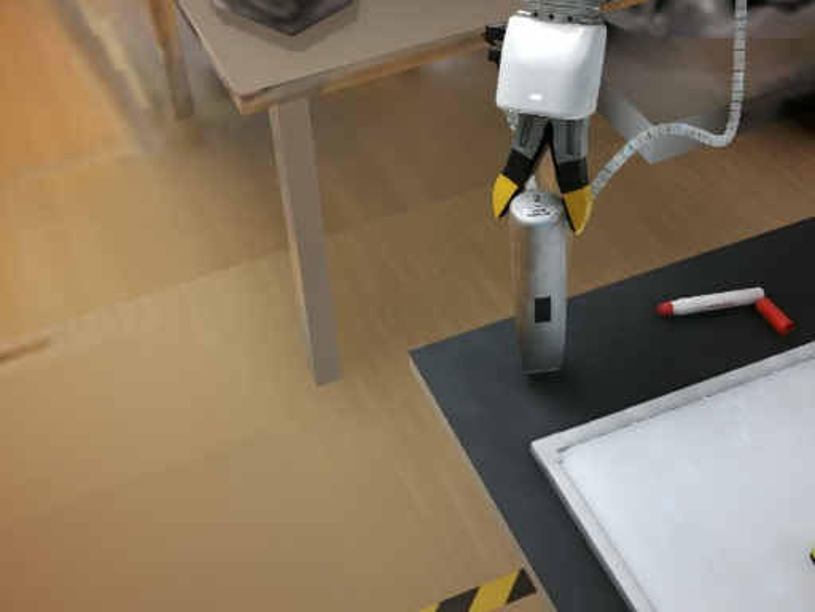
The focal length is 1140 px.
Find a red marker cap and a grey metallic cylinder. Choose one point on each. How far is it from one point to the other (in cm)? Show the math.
Red marker cap: at (768, 308), depth ≈ 121.0 cm
Grey metallic cylinder: at (543, 343), depth ≈ 111.7 cm
Offset across the image ≈ 25.1 cm
Depth offset = 121.0 - 111.7 = 9.3 cm
Straight-line distance = sqrt(offset across the image^2 + depth offset^2) = sqrt(25.1^2 + 9.3^2) = 26.8 cm
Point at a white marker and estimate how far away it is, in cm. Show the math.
Position in the image: (747, 295)
Opposite edges: (654, 311), (763, 294)
Size in the image = sqrt((763 - 654)^2 + (311 - 294)^2) = 110 px
Actual size ≈ 12.0 cm
Depth = focal length * actual size / size in the image = 1140 * 12.0 / 110 = 124.4 cm
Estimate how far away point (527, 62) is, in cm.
93.4
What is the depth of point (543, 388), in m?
1.164
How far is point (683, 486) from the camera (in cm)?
105.9
